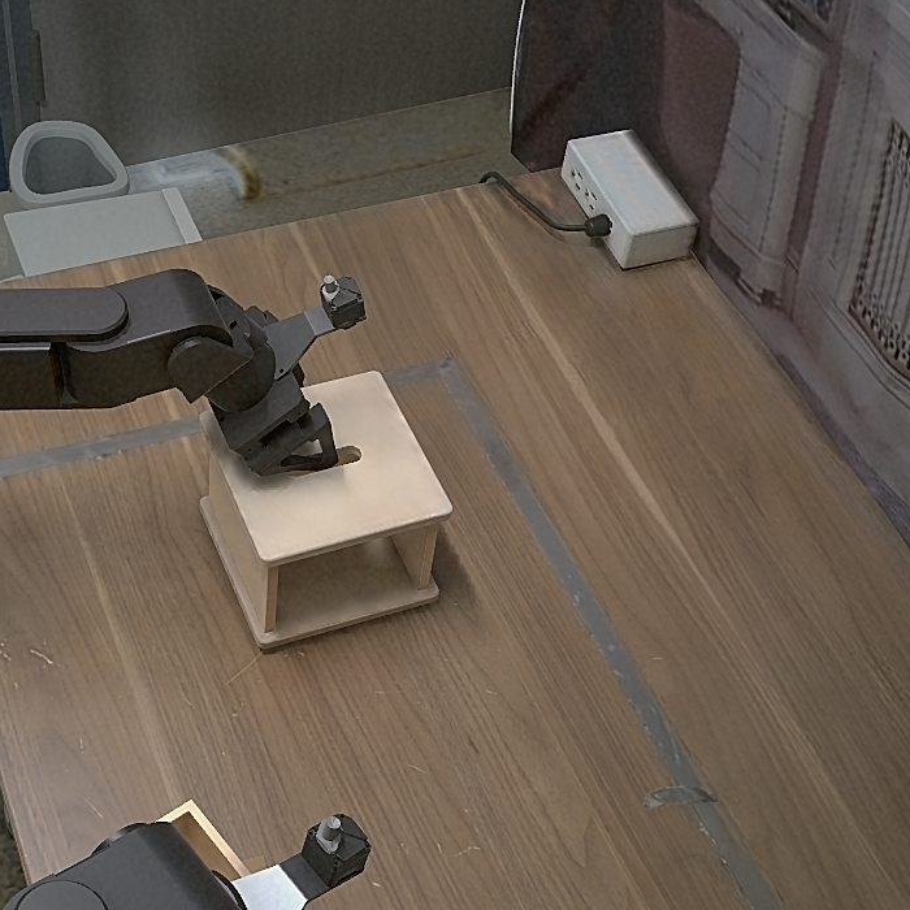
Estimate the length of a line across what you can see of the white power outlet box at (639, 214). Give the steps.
True span ≈ 14.9 cm
Endpoints: (588, 136), (670, 261)
Apparent span = sqrt((670 - 588)^2 + (261 - 136)^2) = 149 px
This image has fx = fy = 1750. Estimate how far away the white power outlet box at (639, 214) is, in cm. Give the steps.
Distance = focal length * true span / apparent span = 1750 * 14.9 / 149 = 175.0 cm
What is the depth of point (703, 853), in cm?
122.8
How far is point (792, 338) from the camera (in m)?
1.52
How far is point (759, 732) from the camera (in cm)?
129.5
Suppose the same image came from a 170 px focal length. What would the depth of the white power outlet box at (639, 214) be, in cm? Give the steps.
Distance = focal length * true span / apparent span = 170 * 14.9 / 149 = 17.0 cm
